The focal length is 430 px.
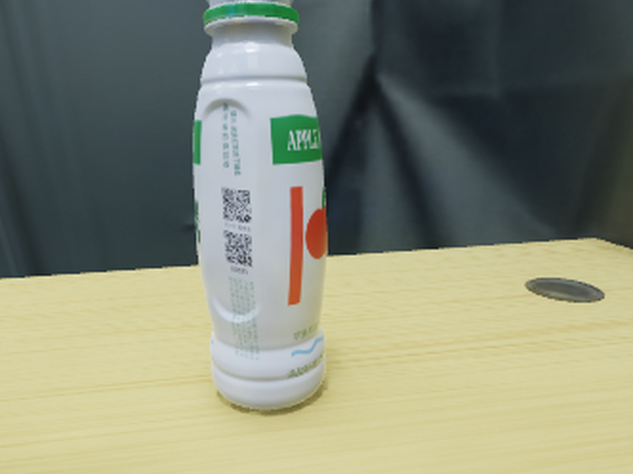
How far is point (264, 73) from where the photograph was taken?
183mm

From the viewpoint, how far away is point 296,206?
0.19 meters

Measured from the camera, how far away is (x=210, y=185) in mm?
194

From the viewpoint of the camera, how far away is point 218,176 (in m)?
0.19

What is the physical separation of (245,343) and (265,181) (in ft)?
0.26

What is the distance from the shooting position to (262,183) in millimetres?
186

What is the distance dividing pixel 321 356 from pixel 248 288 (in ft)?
0.20

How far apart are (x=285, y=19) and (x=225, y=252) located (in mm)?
100

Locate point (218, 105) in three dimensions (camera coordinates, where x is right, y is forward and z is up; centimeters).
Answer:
(-4.6, 18.7, 5.5)

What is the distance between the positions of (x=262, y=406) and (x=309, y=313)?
2.17 inches

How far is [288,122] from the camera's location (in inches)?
7.37

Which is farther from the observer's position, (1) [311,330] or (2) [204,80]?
(1) [311,330]

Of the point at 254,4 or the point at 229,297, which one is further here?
the point at 229,297

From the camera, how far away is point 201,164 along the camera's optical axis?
19.4 centimetres

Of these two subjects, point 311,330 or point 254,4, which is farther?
point 311,330

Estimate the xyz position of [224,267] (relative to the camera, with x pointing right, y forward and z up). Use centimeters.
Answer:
(-4.8, 19.9, -1.4)

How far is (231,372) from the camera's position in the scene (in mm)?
210

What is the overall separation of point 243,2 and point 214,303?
0.426ft

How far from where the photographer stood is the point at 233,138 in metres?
0.18

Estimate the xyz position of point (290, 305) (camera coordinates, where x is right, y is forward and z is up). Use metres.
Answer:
(-0.017, 0.203, -0.033)

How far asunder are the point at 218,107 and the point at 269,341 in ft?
0.36
